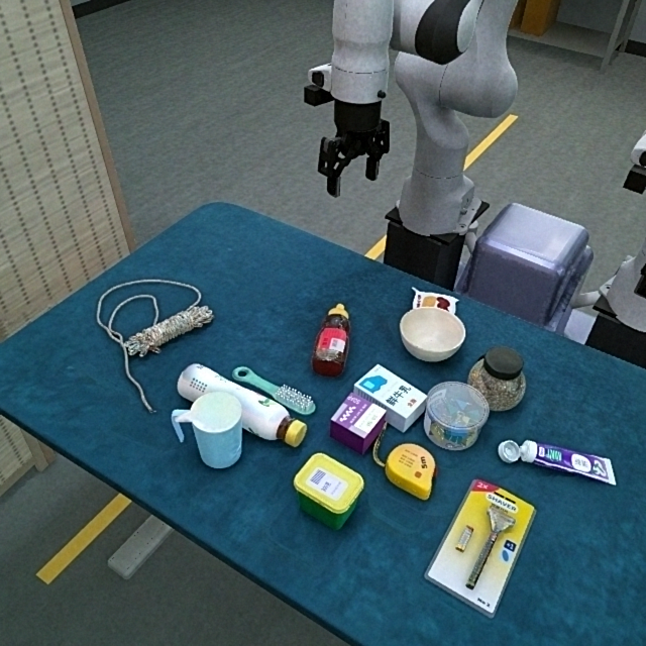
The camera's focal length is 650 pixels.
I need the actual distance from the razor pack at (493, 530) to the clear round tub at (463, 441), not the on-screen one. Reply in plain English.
I'd say 15.1 cm.

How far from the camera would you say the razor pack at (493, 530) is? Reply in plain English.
Its depth is about 92.3 cm.

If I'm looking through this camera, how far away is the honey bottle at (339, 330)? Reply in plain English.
About 117.3 cm from the camera.

